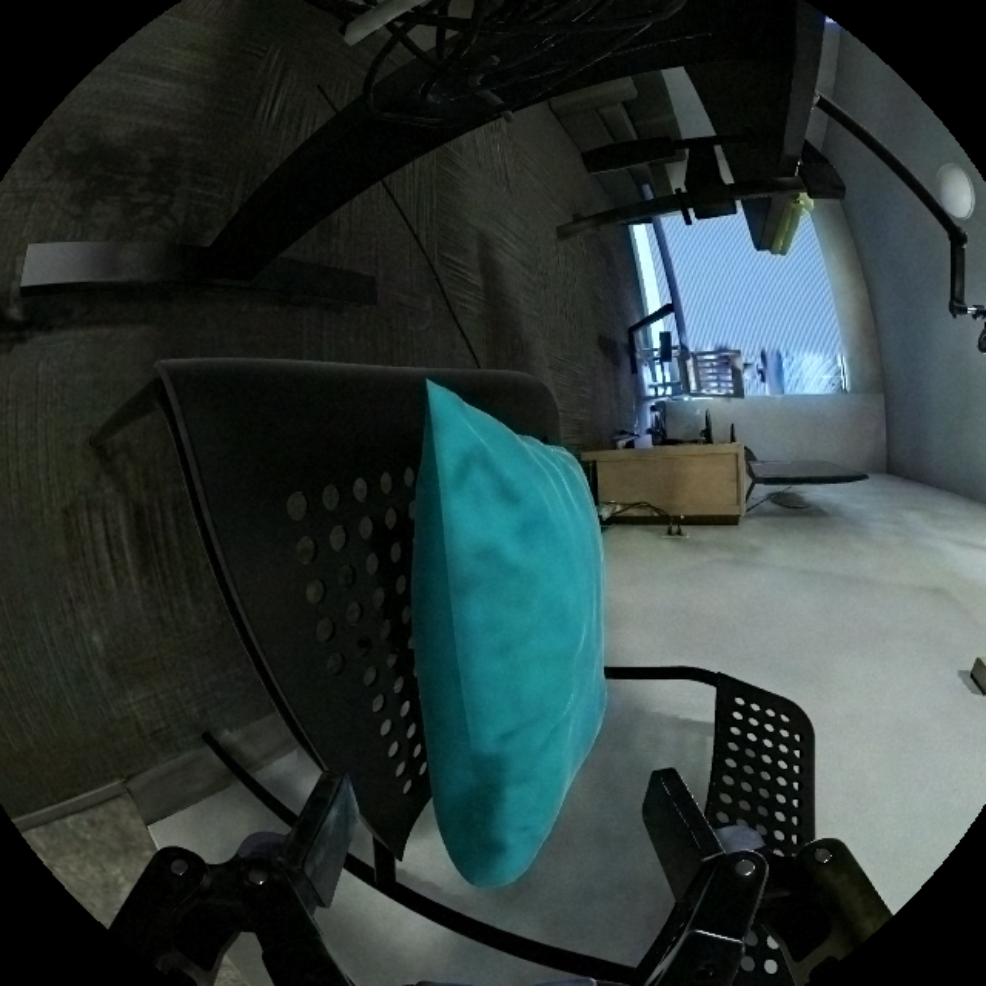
Operator: What is the remaining forward travel for the fingers to reach the black chair at (242, 467)?
(A) 5cm (B) 8cm
Robot: A
Operator: Is the teal cushion at (490, 584) within a radius of 15cm around the gripper fingertips?
(A) Yes (B) No
Robot: A
Operator: I'm teleoperating. How do I nudge the gripper in its own frame to get to pixel (359, 392)?
(A) left 8cm, down 14cm and forward 13cm (B) right 8cm, down 14cm and forward 13cm (C) right 8cm, up 14cm and forward 13cm (D) left 8cm, up 14cm and forward 13cm
Robot: D
Operator: Left of the end effector or right of it, where's the black chair at (242, 467)?
(A) right (B) left
Robot: B
Operator: Determine the left-right offset of pixel (461, 801) from the fingertips. Round it.
Robot: Left 2cm.
